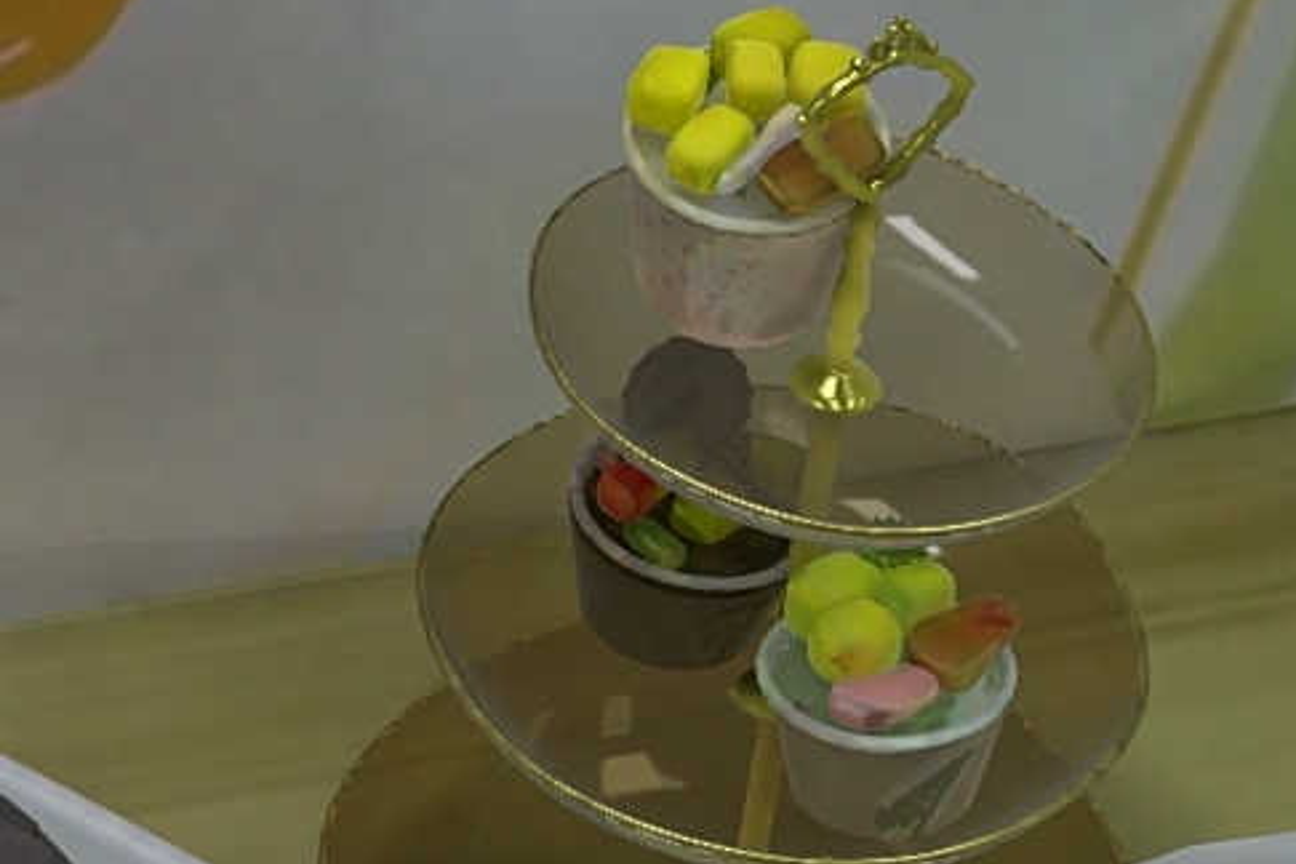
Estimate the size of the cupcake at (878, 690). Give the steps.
Real size ≈ 7.4 cm
Opposite edges: (827, 826), (928, 560)
Size in pixels = √((928 - 827)² + (826 - 560)²) = 285 px
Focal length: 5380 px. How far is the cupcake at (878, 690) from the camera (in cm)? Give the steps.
Distance = focal length · real size / size in pixels = 5380 · 7.4 / 285 = 139.7 cm
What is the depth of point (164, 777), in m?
1.538
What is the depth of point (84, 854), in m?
1.381
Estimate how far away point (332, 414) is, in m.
1.581
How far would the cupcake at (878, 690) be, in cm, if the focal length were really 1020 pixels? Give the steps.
Distance = focal length · real size / size in pixels = 1020 · 7.4 / 285 = 26.5 cm
